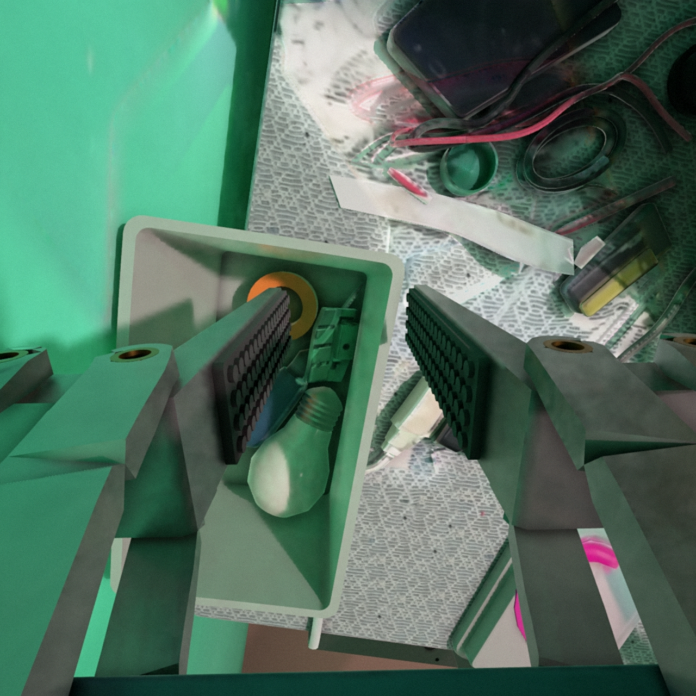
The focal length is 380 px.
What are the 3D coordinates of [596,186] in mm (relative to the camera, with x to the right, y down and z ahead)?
(149, -97, 226)

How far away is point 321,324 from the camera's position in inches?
8.58

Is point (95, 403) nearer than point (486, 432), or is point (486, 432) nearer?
point (95, 403)

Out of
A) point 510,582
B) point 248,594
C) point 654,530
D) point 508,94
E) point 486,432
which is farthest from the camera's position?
point 510,582

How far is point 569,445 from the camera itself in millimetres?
35

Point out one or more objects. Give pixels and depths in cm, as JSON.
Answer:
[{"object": "thin dark strip", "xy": [643, 193], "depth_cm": 22.3}, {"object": "green plastic cap", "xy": [467, 176], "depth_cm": 22.2}, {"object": "long white strip", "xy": [442, 209], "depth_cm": 22.4}, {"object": "light bulb", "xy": [299, 448], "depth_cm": 21.4}, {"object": "white extension socket", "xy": [420, 418], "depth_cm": 23.2}]

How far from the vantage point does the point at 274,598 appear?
0.587 ft

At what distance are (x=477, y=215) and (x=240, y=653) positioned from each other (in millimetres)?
1280

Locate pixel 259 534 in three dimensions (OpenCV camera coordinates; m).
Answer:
(-0.051, 0.107, 0.216)

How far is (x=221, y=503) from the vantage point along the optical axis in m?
0.24

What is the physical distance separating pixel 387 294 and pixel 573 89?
0.518 ft

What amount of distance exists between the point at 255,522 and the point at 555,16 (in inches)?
12.78

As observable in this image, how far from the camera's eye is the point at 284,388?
224 millimetres

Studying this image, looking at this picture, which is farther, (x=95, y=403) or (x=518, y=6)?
(x=518, y=6)

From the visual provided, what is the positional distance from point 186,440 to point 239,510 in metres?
0.20

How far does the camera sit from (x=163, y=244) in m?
0.16

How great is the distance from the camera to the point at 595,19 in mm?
199

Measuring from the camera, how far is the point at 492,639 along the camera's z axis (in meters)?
0.27
